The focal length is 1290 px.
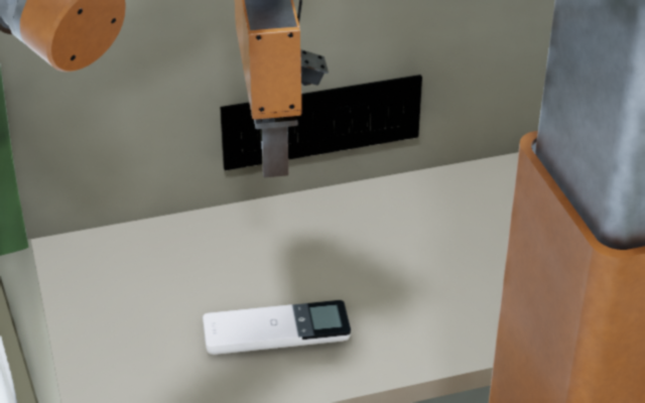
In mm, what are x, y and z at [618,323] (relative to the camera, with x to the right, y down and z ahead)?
(191, 79, 834)

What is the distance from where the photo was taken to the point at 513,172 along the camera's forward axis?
1.767 m

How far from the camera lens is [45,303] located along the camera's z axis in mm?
1557

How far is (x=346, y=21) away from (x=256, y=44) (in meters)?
0.526

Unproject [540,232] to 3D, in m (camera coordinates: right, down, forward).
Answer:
(0.149, 0.021, 0.880)

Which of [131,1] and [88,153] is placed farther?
[88,153]

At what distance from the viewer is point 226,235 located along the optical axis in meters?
1.660

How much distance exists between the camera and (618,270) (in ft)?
2.636

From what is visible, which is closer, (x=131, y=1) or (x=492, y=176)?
(x=131, y=1)

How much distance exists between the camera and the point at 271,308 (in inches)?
59.93

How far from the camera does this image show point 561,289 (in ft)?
2.829

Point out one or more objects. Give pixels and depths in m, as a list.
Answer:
- dark wall panel (382, 107): 1.678 m
- white air conditioner remote (224, 326): 1.498 m

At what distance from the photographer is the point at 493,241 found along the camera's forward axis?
1.652 m

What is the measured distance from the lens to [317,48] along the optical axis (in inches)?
63.17

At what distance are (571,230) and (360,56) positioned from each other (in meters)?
0.833

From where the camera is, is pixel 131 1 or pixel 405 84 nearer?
pixel 131 1

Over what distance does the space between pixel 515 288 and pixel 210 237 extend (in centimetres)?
76.7

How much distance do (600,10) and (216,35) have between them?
2.785 feet
